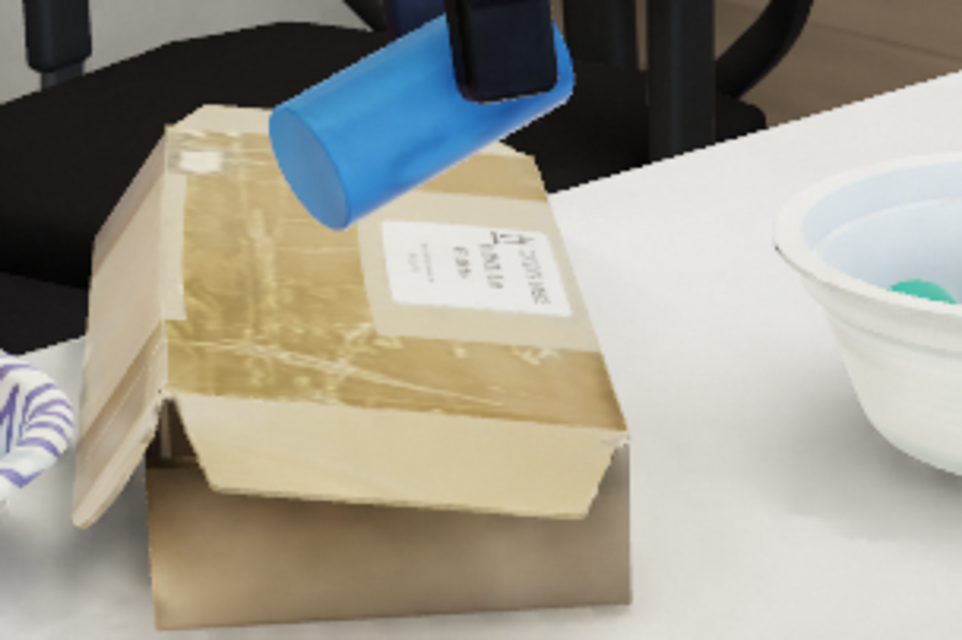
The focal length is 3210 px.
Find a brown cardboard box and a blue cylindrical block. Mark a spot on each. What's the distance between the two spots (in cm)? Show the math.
Brown cardboard box: pixel (276, 441), depth ~ 79.1 cm
Blue cylindrical block: pixel (378, 99), depth ~ 67.7 cm
Gap across the image ~ 8.8 cm
Depth gap = 79.1 - 67.7 = 11.4 cm
Distance = sqrt(gap across the image**2 + depth gap**2) = sqrt(8.8**2 + 11.4**2) = 14.4 cm
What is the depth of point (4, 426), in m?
0.882
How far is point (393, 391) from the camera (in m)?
0.822
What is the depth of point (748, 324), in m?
1.022
